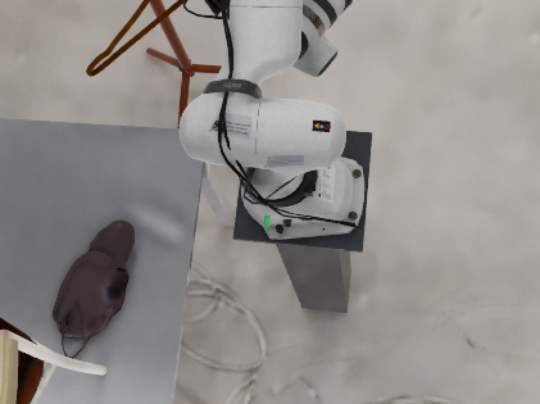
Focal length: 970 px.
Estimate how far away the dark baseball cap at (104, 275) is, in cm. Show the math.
Physical span ≈ 26.6 cm
Endpoints: (60, 332), (134, 239)
Apparent span = sqrt((134 - 60)^2 + (332 - 239)^2) = 119 px
Depth = focal length * physical span / apparent span = 970 * 26.6 / 119 = 216.8 cm
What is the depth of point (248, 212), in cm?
180.8
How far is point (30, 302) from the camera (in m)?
2.239
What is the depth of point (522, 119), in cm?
286.2
